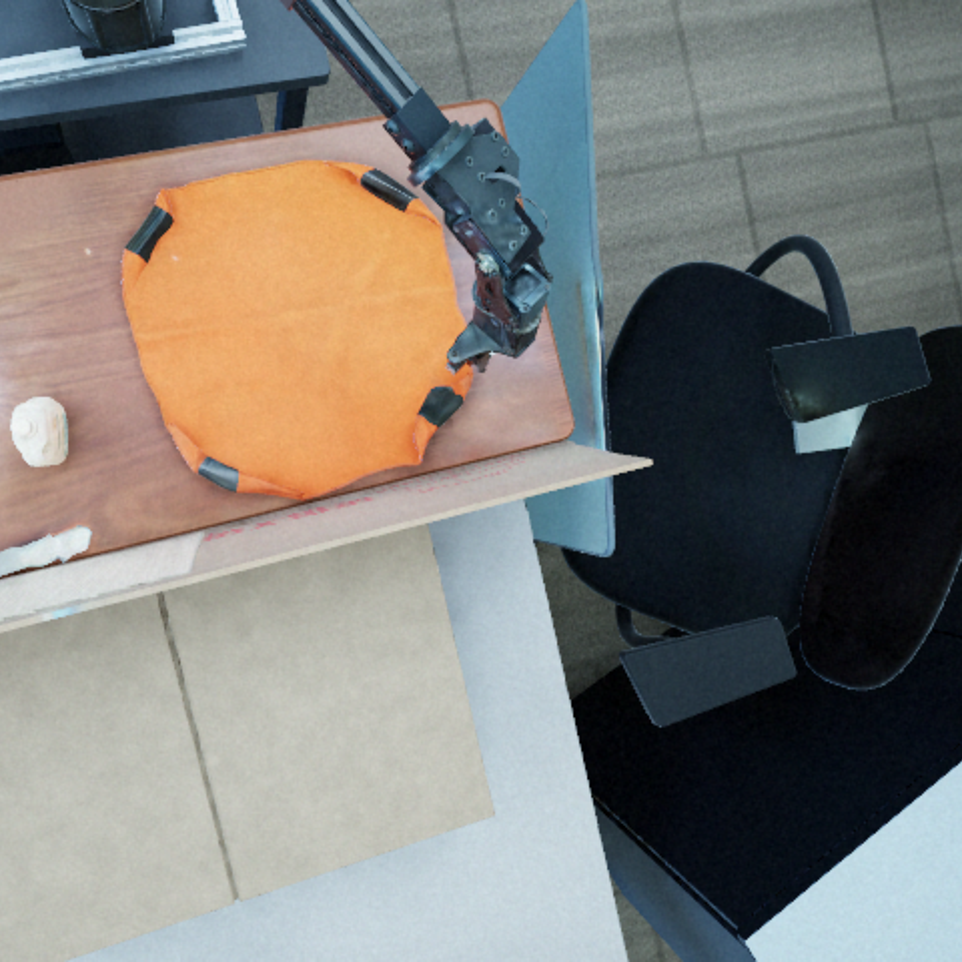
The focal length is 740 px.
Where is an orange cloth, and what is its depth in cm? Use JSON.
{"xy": [299, 399], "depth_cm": 69.6}
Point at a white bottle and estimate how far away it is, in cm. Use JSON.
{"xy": [45, 453], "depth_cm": 60.9}
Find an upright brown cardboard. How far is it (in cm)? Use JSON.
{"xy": [295, 530], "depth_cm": 60.9}
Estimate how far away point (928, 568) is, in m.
0.869
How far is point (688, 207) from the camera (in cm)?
160.9
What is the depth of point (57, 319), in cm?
66.0
